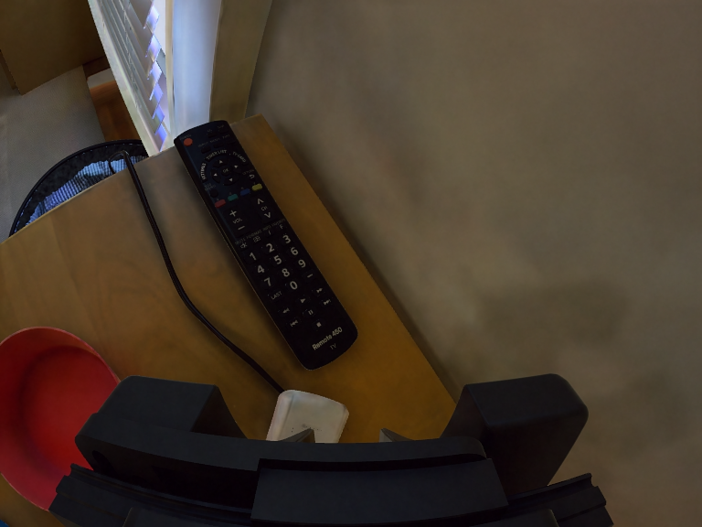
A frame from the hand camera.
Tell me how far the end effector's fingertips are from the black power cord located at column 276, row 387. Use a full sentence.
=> The black power cord located at column 276, row 387 sits 0.092 m from the gripper's fingertips.
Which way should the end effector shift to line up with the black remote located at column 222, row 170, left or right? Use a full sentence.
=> From the hand's current position, the black remote located at column 222, row 170 is to the left.
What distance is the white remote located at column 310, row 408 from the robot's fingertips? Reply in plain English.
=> Distance from the fingertips to the white remote located at column 310, row 408: 0.063 m.
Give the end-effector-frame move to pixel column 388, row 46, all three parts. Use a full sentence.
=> In gripper coordinates, the offset from the fingertips to pixel column 388, row 46 is 0.026 m right, 0.190 m up and 0.108 m forward.
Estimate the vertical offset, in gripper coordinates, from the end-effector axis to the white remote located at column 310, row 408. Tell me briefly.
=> Go 0.032 m down.
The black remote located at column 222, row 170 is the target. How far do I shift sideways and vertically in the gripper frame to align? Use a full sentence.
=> It's 0.094 m left and 0.109 m up in the gripper's frame.
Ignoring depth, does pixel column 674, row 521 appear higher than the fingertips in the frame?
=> No.
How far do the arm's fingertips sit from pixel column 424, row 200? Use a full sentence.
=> The Euclidean distance from the gripper fingertips to pixel column 424, row 200 is 0.158 m.
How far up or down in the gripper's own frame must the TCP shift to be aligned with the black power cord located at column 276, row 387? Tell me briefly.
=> You'd move 0.032 m down.
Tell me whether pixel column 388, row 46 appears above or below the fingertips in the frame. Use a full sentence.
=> Pixel column 388, row 46 appears above the fingertips in the frame.
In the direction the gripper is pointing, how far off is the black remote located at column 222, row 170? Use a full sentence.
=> For the fingertips to be even with the black remote located at column 222, row 170, the arm must advance 0.140 m.
